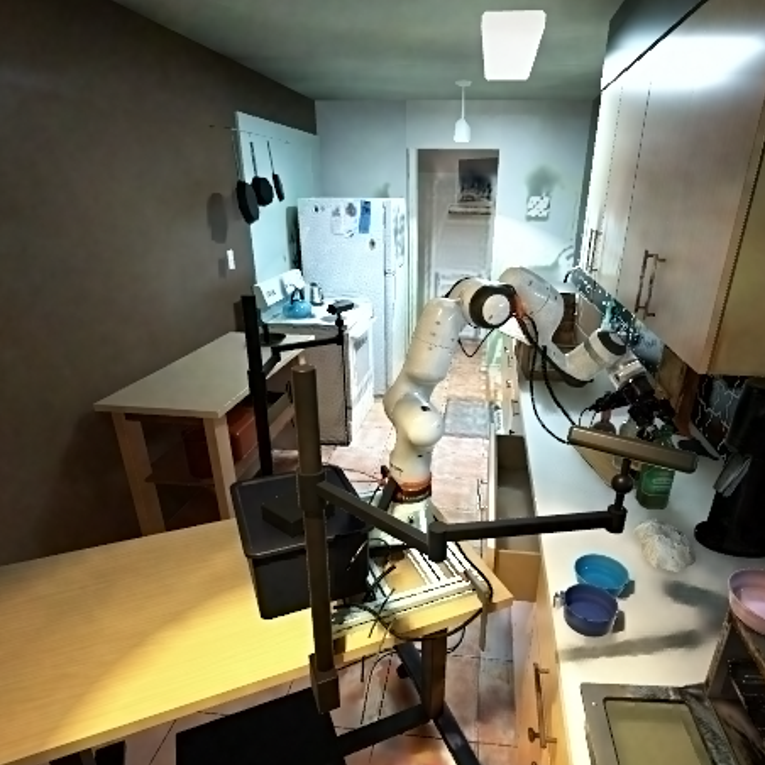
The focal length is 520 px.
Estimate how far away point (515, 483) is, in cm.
206.6
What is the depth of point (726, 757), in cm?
75.0
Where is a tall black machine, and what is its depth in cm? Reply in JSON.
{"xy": [759, 410], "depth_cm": 114.9}
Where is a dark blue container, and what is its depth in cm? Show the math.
Location: (598, 605)
Endpoints: (585, 583), (585, 636)
Span in the image = 636 − 583 = 53 px
Physical span ≈ 11.5 cm
Distance = focal length × physical span / span in the image = 520 × 11.5 / 53 = 112.8 cm
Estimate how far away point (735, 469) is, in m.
1.23
